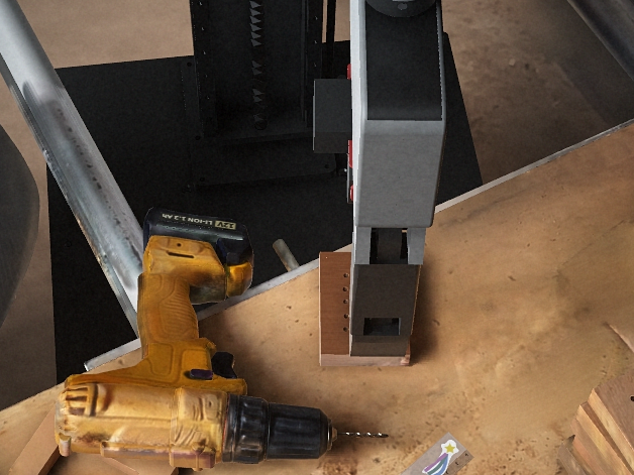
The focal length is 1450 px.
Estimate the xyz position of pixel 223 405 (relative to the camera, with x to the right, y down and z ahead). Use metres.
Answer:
(-0.064, 0.116, 0.999)

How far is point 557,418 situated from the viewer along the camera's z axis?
1055 millimetres

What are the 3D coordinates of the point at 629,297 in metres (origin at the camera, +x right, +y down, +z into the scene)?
(0.239, 0.046, 1.108)

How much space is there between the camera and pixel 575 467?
1002mm

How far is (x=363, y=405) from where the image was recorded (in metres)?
1.057

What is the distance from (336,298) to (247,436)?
0.140 metres

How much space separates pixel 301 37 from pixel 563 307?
0.607m

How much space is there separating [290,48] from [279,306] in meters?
0.586

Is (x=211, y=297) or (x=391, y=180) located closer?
(x=391, y=180)

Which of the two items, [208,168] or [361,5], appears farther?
[208,168]

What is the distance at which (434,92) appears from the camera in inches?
29.55

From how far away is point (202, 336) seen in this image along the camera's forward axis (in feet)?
3.558

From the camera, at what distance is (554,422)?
3.455 feet

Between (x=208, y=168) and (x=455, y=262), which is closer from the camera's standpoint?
(x=455, y=262)

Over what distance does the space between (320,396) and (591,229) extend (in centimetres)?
25.8

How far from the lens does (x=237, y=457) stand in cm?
100.5

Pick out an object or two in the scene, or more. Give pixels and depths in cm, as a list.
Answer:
- wooden block (602, 443): 95.1 cm
- yellow cordless drill (198, 387): 102.0 cm

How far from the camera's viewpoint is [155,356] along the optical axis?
3.379 feet
